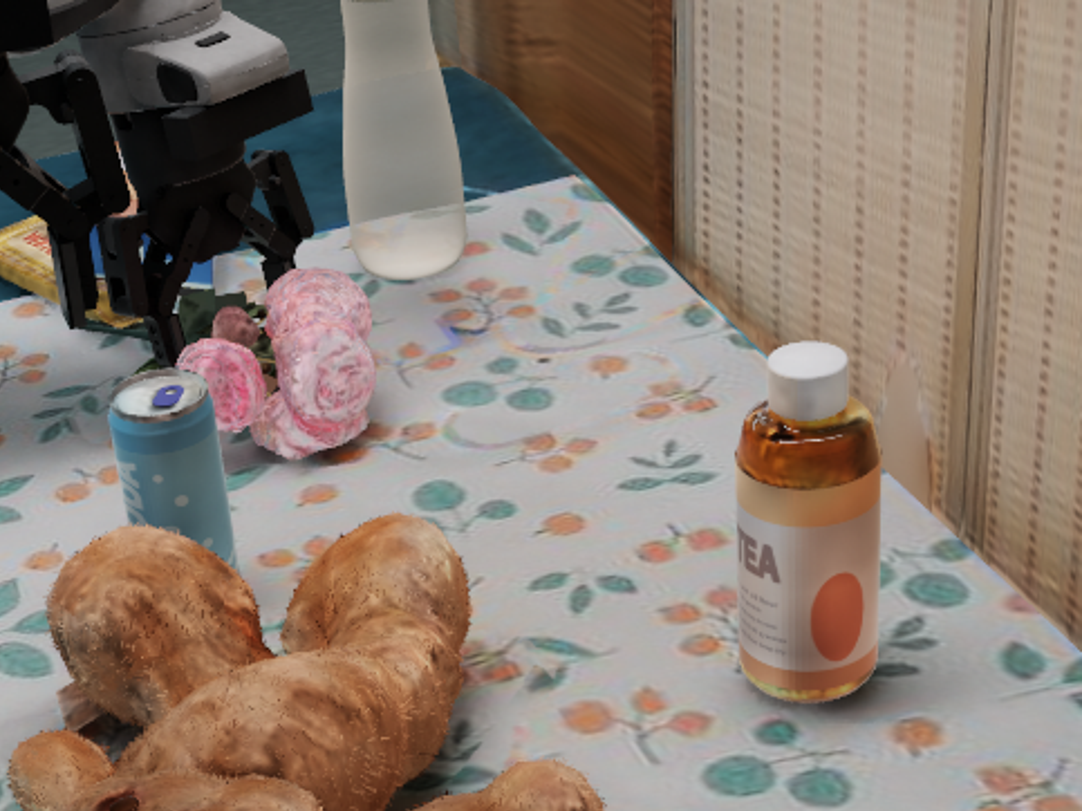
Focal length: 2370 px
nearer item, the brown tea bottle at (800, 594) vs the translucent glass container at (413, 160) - The brown tea bottle.
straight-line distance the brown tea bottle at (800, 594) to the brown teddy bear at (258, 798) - 1 foot.
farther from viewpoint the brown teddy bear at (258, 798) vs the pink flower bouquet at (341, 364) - The pink flower bouquet.
